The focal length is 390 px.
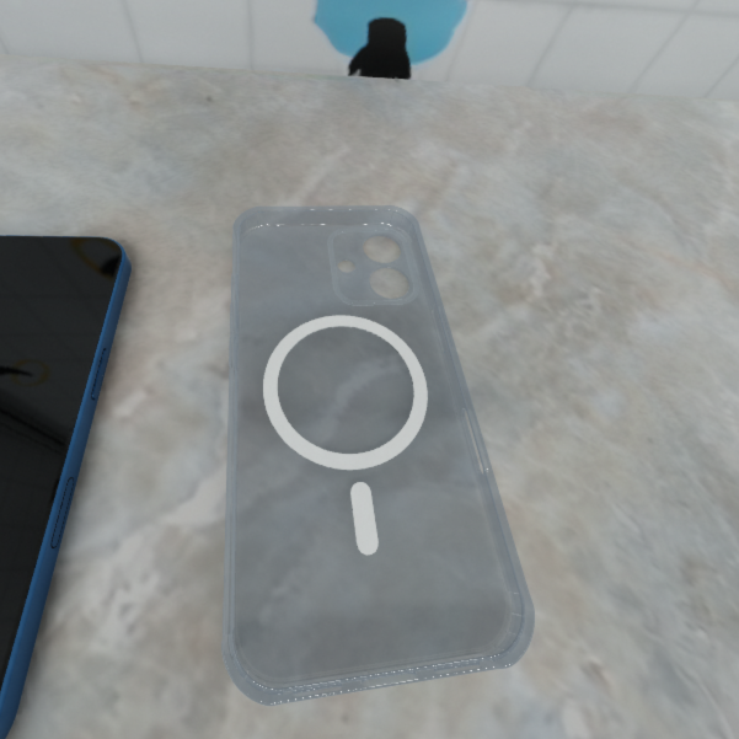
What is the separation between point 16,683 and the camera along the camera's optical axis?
8.3cm

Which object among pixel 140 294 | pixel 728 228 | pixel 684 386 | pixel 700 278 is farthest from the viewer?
pixel 728 228

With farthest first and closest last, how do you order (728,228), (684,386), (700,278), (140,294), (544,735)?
(728,228), (700,278), (684,386), (140,294), (544,735)

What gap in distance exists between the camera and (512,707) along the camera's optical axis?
105 millimetres

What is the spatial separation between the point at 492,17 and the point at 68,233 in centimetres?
27.0

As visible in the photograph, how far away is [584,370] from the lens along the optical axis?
0.503ft

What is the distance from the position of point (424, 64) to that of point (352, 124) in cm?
9.6

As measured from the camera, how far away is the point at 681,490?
139 millimetres

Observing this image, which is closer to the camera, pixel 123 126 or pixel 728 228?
pixel 123 126

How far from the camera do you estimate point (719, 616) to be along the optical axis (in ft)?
0.407

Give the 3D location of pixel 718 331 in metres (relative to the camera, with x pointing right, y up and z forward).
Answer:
(0.140, 0.018, 0.174)

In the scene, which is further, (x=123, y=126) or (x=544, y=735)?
(x=123, y=126)

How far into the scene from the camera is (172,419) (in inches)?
4.60

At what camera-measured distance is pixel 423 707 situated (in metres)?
0.101

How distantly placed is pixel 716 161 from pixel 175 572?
1.084 ft

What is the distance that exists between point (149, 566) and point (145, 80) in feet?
0.790

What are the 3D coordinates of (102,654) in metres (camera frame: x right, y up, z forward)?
(-0.064, -0.067, 0.091)

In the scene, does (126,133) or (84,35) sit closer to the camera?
(126,133)

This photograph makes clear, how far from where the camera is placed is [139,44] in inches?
8.14

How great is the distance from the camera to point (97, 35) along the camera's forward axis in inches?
7.81

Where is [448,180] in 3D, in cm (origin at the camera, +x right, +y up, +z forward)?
(3.8, 9.6, 19.1)

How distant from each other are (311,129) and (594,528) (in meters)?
0.210

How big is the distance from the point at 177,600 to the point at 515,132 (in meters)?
0.264
